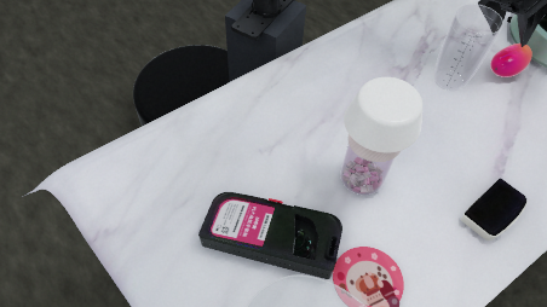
the black case at pixel [310, 249] real width (cm):
10.5
grip width for the white bowl at pixel [387, 122] (cm):
10.9
the black case at pixel [310, 249] real-world length (cm):
21.7
